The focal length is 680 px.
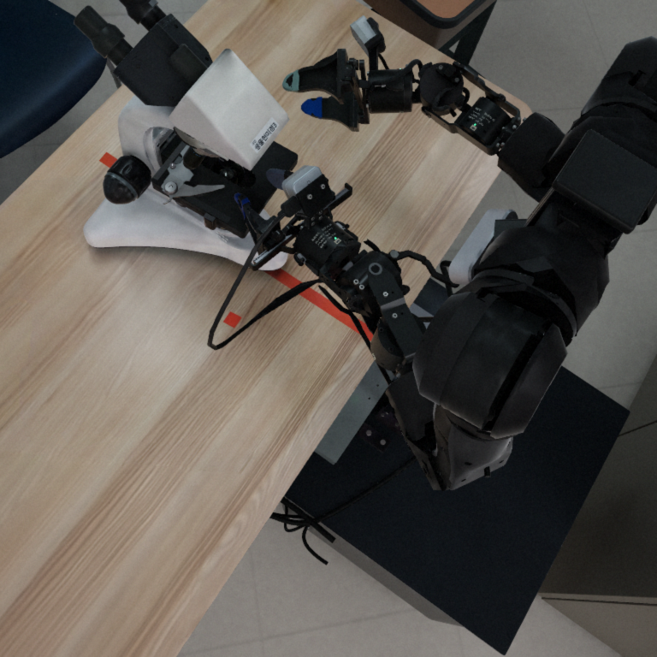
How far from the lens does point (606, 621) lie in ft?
4.592

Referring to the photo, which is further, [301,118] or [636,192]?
[301,118]

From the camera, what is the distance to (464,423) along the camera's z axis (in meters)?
0.562

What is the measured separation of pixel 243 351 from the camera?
99.6 cm

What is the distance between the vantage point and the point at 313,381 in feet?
3.255

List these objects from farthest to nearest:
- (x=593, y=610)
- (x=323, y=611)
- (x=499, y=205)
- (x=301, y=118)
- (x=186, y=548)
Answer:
(x=499, y=205) → (x=323, y=611) → (x=593, y=610) → (x=301, y=118) → (x=186, y=548)

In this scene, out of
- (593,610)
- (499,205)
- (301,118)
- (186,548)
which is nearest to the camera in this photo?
(186,548)

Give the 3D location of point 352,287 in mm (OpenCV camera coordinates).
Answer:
(27, -47, 766)

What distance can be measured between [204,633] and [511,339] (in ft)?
4.236

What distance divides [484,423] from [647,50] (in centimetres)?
35.9

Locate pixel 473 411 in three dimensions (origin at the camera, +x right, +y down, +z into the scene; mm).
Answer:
(107, 62, 502)

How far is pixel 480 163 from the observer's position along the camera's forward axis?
1.161 meters

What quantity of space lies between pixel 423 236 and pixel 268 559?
0.890 m

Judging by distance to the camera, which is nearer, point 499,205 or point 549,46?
point 499,205

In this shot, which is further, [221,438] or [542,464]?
[542,464]

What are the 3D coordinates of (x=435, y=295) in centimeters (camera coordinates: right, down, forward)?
(20.6, -6.4, 131.4)

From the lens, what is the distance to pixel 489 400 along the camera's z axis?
48.8 cm

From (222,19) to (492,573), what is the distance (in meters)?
1.071

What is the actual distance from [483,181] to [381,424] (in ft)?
1.503

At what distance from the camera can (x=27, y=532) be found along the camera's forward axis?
0.877m

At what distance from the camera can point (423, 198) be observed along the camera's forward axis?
3.685 ft

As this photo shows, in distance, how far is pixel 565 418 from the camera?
1258mm

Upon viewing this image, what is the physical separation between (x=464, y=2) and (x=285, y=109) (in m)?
0.424
